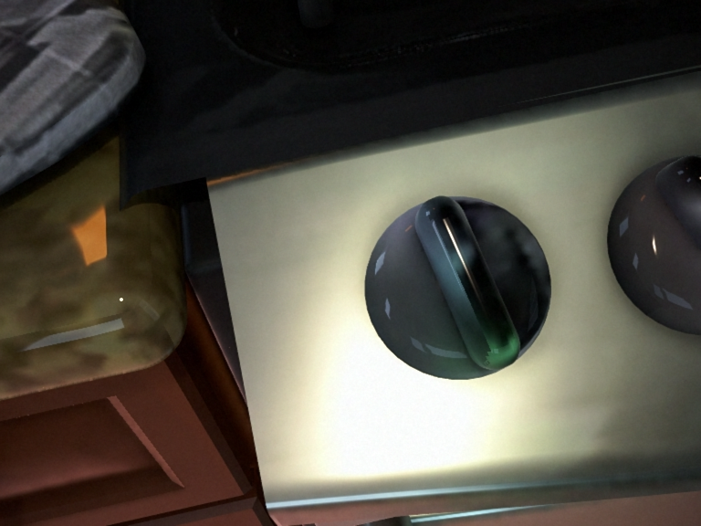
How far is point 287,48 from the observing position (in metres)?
0.269

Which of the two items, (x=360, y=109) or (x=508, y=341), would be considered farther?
(x=360, y=109)

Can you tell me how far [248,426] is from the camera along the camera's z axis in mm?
363

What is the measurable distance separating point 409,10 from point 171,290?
13.9cm

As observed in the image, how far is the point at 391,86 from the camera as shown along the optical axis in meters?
0.228

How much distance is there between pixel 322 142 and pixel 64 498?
235 millimetres

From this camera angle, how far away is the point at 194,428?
31.2 centimetres

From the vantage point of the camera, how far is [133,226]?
21.5cm

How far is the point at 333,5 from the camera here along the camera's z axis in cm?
28.3

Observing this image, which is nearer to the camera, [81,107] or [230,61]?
[81,107]

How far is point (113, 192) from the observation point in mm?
222

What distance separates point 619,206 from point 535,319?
4.2 centimetres

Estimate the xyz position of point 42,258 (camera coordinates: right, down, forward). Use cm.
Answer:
(-8.5, -0.1, 20.9)

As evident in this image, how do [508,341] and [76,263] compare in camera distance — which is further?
[76,263]

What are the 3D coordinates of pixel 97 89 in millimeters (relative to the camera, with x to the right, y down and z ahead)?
(-73, -50, 218)

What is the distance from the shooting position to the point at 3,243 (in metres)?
0.214

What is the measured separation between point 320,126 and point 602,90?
0.082m
